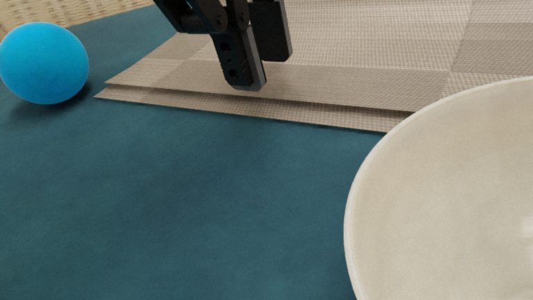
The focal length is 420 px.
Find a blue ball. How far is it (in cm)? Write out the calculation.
Position in the image: (33, 57)
Endpoints: (44, 22), (44, 103)
Span in the image = 103 - 22 = 81 px
Physical span ~ 6.1 cm
Depth = focal length * physical span / span in the image = 420 * 6.1 / 81 = 31.6 cm
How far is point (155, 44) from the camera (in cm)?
40.3
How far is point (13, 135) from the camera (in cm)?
31.3
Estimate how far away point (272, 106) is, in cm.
26.2
